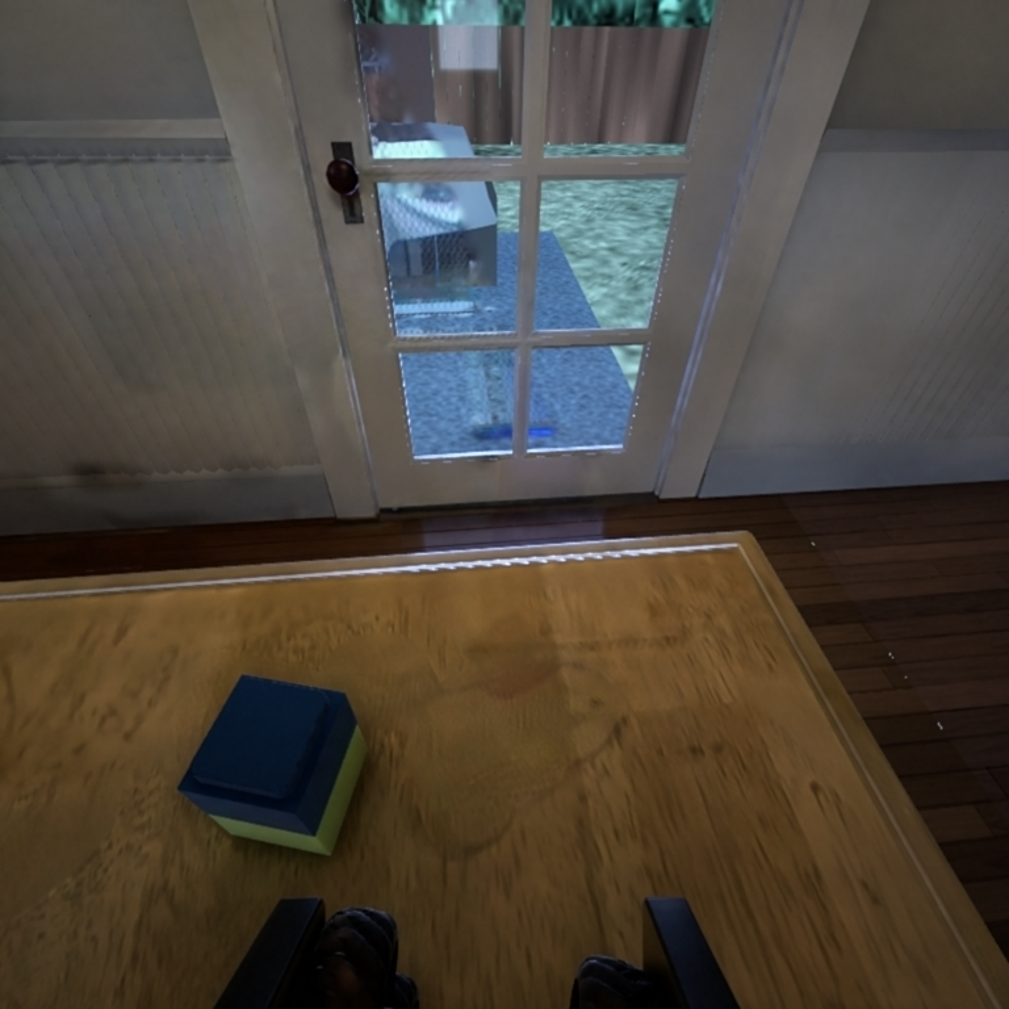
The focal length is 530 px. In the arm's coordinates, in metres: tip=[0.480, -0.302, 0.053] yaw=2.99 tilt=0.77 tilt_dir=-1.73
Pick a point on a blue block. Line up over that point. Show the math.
Blue block: pixel (252, 765)
Where the gripper would land: (488, 985)
Offset right in the image ~ -0.059 m
Offset up in the image ~ 0.037 m
Image right, in the arm's axes = (cos(yaw), sin(yaw)) = (cos(2.99), sin(2.99)) = (-0.989, 0.151)
Image up, in the arm's axes = (-sin(yaw), cos(yaw)) = (-0.151, -0.989)
Move = offset right * image right + offset up * image up = -0.059 * (-0.989, 0.151) + 0.037 * (-0.151, -0.989) = (0.053, -0.046) m
Goal = tip + move = (0.480, -0.302) + (0.053, -0.046) = (0.533, -0.348) m
Length of the move = sqrt(0.053**2 + (-0.046)**2) = 0.070 m
Already lined up (within 0.02 m)? 0.070 >= 0.02, so no
